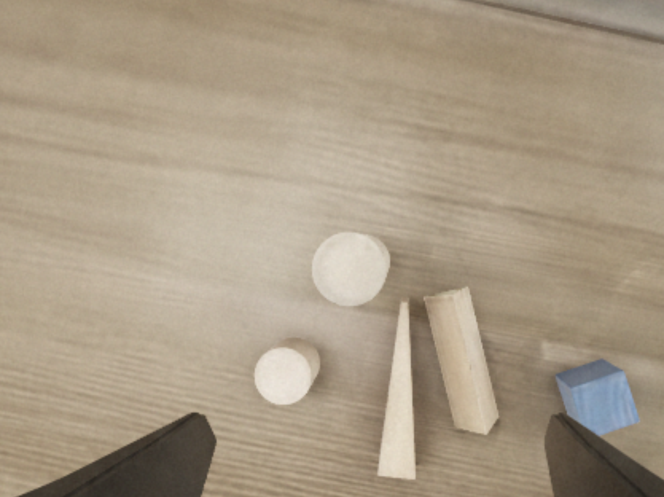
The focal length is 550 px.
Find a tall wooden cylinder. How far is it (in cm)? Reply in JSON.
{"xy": [347, 281], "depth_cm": 21.4}
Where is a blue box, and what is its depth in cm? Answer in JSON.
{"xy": [585, 386], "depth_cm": 27.9}
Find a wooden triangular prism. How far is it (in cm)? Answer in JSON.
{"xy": [456, 351], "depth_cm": 29.1}
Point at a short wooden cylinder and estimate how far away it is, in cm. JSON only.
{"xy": [289, 386], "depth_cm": 27.5}
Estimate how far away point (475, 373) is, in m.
0.29
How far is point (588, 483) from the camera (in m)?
0.09
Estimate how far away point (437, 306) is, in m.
0.30
